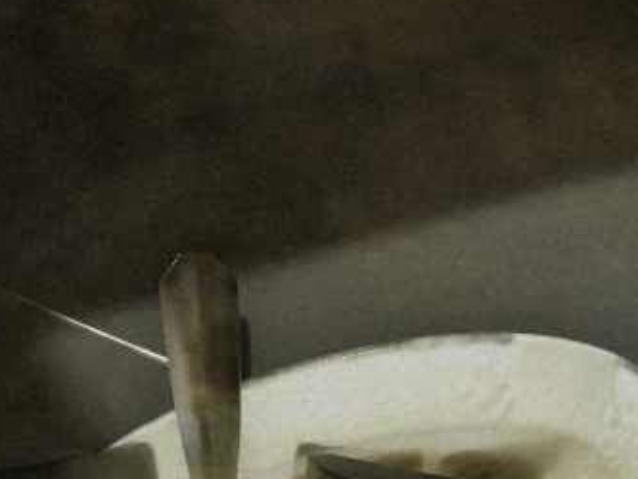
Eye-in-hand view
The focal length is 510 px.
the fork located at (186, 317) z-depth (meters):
0.094
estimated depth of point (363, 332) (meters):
0.142
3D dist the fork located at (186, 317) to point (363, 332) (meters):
0.062
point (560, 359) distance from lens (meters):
0.115
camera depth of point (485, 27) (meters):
0.129
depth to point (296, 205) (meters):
0.133
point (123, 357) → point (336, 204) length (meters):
0.073
